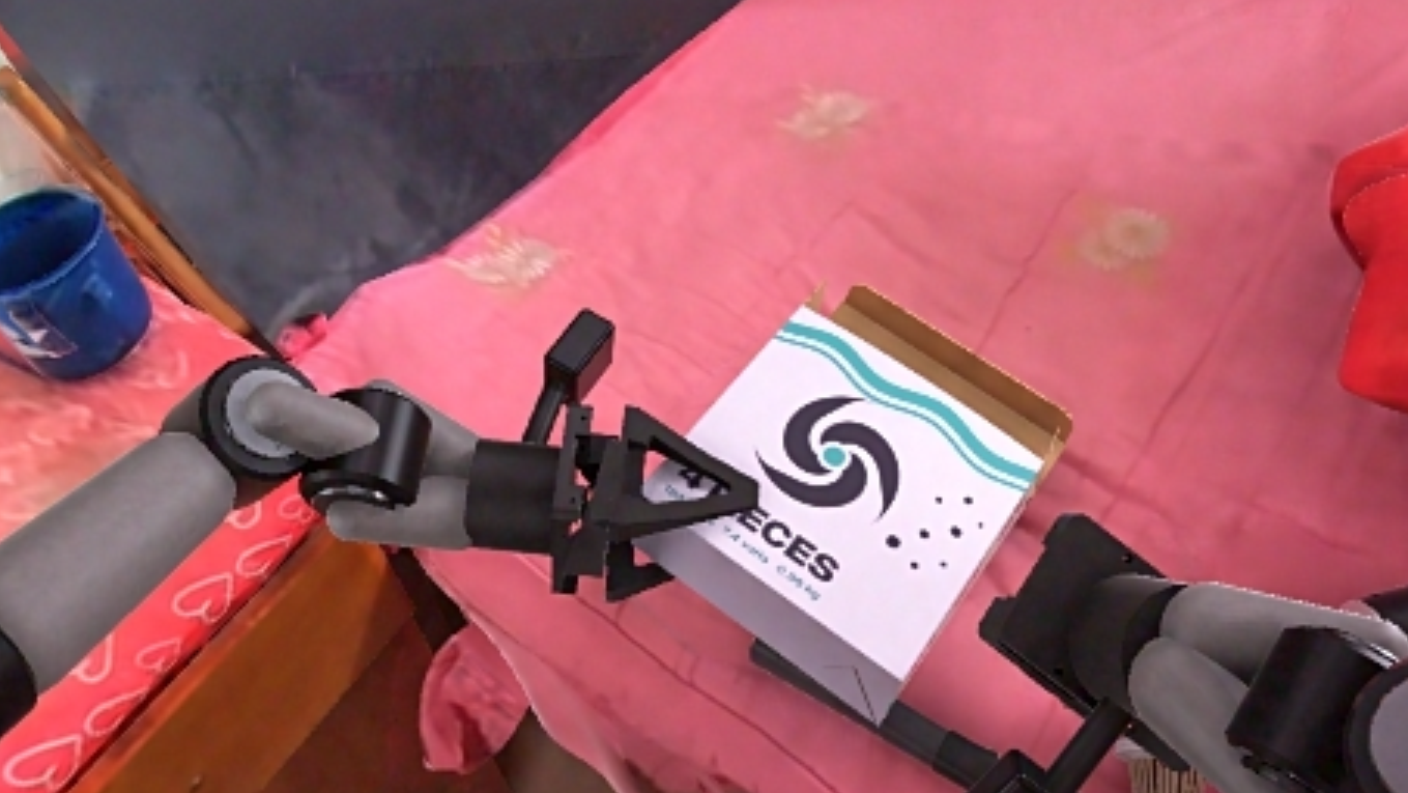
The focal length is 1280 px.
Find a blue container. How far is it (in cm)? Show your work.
Position in the image: (88, 287)
Endpoints: (3, 333), (108, 228)
Span in the image = √((108 − 3)² + (333 − 228)²) = 148 px
True span ≈ 8.7 cm
Distance from the camera = focal length × true span ÷ span in the image = 1280 × 8.7 ÷ 148 = 75.2 cm
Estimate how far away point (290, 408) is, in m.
0.596
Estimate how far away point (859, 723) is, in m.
0.688
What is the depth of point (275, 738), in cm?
79.7
